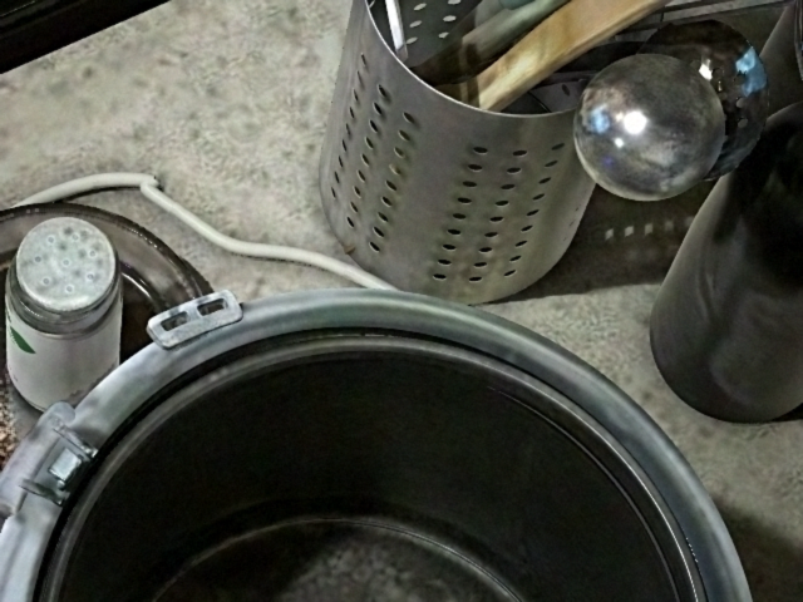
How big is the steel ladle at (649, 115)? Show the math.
Real size ≈ 5.6 cm
Edges: (577, 154), (709, 83)
Size in pixels = √((709 − 577)² + (154 − 83)²) = 150 px
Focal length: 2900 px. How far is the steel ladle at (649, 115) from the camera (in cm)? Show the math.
Depth = focal length × real size ÷ size in pixels = 2900 × 5.6 ÷ 150 = 108.3 cm
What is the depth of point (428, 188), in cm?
116.8
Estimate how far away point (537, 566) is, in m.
1.116
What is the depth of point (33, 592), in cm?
97.3
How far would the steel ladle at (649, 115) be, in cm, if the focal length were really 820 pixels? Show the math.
Depth = focal length × real size ÷ size in pixels = 820 × 5.6 ÷ 150 = 30.6 cm
